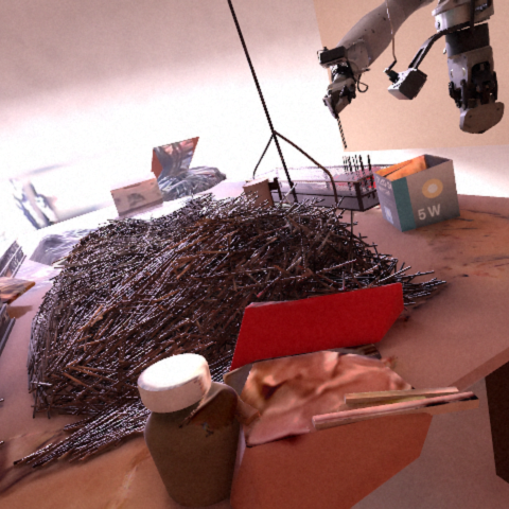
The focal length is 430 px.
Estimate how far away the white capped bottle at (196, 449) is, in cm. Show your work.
Real size ≈ 7.9 cm
Endpoints: (156, 467), (239, 431)
Size in the image = √((239 − 156)² + (467 − 431)²) = 90 px
Depth = focal length × real size / size in the image = 430 × 7.9 / 90 = 37.7 cm
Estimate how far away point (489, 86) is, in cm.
60.7
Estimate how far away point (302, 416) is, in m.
0.38
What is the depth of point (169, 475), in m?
0.38
